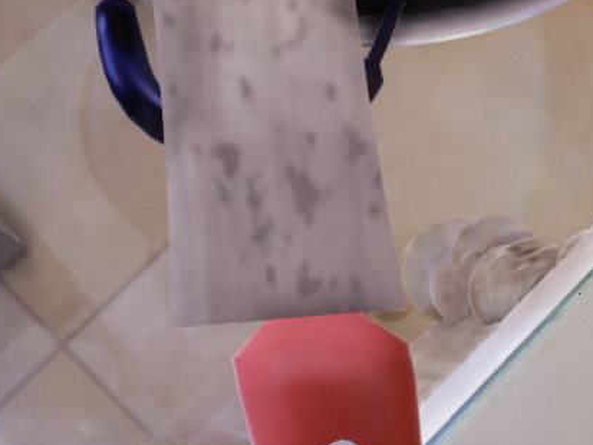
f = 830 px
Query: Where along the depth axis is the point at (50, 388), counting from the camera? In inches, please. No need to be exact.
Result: The depth is 26 in.
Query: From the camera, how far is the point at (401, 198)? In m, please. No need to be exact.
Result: 0.74 m.
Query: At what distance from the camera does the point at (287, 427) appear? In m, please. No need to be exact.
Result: Looks like 0.10 m.
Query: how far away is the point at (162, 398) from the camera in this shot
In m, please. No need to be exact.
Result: Around 0.68 m.
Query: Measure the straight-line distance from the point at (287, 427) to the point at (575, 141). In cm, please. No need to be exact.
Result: Looks like 72 cm.
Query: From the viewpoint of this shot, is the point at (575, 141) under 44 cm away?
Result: no
